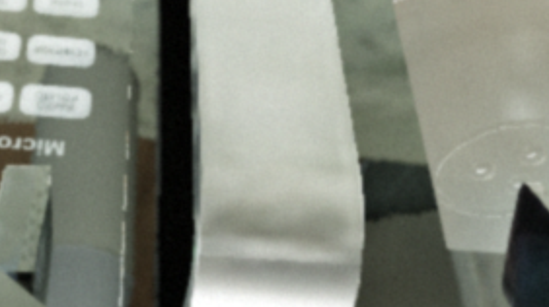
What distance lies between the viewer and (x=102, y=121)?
22.5cm

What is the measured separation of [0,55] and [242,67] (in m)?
0.073

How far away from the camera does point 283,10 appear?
8.05 inches

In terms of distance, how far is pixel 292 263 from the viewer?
0.573 ft

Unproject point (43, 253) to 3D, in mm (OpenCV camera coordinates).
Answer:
(-33, 14, 135)

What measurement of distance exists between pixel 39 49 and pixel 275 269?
9.7cm

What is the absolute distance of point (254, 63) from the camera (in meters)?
0.193

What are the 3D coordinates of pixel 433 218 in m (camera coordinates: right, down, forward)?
(0.036, 0.015, 0.228)

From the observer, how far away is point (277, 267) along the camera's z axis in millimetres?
174

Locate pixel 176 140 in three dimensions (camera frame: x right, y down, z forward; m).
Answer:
(-0.023, -0.003, 0.226)

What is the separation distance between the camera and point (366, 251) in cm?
21.8

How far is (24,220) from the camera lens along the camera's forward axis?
0.442 feet

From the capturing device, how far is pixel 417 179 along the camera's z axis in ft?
0.768

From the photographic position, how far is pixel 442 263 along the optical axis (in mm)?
221
